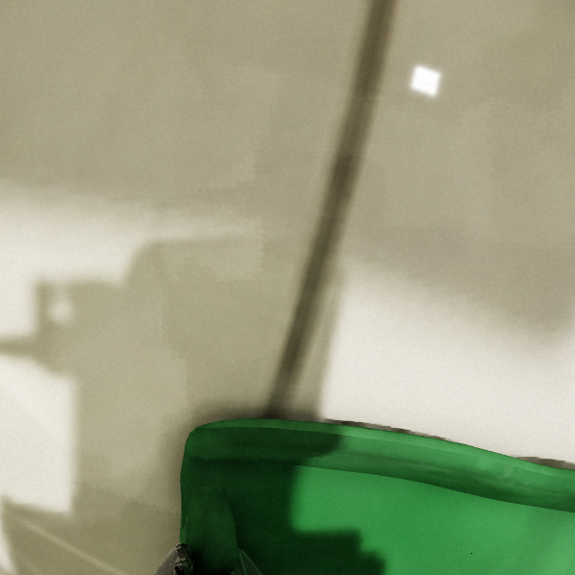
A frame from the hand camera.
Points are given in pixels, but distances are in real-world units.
point-to-point distance the point at (278, 114)–the point at (455, 86) - 3.7 cm
camera range to the point at (455, 86) - 8.1 cm
the point at (278, 114) z distance from camera - 8.3 cm
sensor-to-point at (506, 155) distance - 8.3 cm
